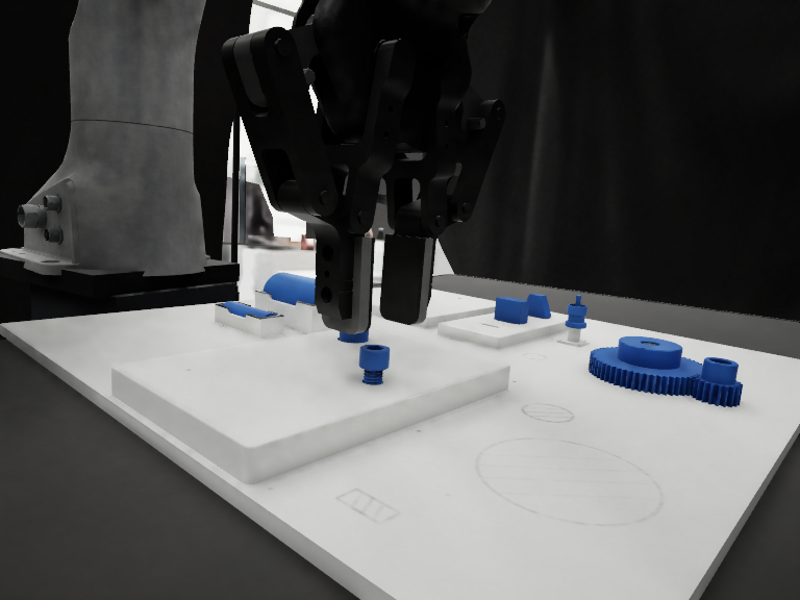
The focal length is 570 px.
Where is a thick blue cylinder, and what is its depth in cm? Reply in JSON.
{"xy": [285, 285], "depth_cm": 39.5}
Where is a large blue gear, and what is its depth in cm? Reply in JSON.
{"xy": [667, 369], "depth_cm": 30.6}
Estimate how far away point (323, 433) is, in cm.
19.3
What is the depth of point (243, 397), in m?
0.21
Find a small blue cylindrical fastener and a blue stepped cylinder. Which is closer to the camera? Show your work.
Small blue cylindrical fastener: at (373, 358), depth ≈ 23.3 cm
Blue stepped cylinder: at (576, 318), depth ≈ 38.9 cm
Comparison: 23.3 < 38.9
Closer to the camera: small blue cylindrical fastener
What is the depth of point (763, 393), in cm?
30.8
